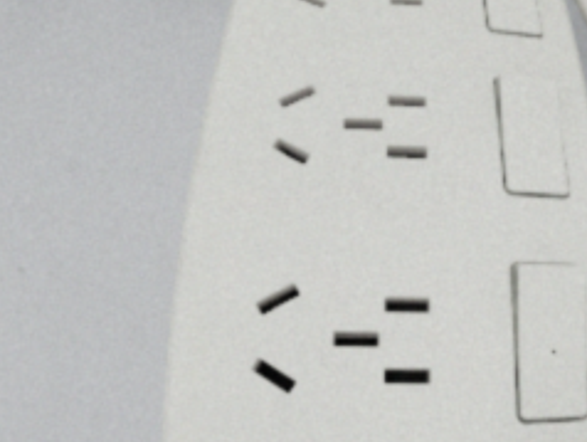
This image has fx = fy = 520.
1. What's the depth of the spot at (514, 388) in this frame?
The camera is 3.2 inches from the spot at (514, 388).
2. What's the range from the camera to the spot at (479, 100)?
Roughly 4.2 inches.
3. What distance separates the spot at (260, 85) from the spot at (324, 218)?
Roughly 1.4 inches in a straight line.
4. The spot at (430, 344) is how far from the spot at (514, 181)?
My estimate is 1.5 inches.
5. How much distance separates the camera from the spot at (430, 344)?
About 3.4 inches from the camera.
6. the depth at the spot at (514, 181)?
Estimated at 3.8 inches.
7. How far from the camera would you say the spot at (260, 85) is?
I'd estimate 4.5 inches.
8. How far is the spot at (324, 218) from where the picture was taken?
The depth is 3.9 inches.
